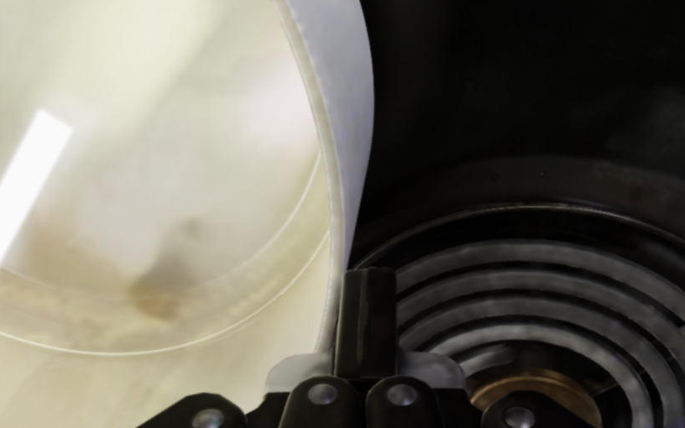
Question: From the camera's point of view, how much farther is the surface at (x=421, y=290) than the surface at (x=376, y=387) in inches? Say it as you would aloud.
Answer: seven inches

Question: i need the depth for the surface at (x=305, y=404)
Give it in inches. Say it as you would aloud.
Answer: five inches

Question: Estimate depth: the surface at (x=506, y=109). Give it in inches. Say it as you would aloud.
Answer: ten inches

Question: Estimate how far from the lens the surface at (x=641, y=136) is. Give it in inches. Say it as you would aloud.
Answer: ten inches

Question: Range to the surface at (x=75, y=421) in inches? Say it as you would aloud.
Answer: eleven inches

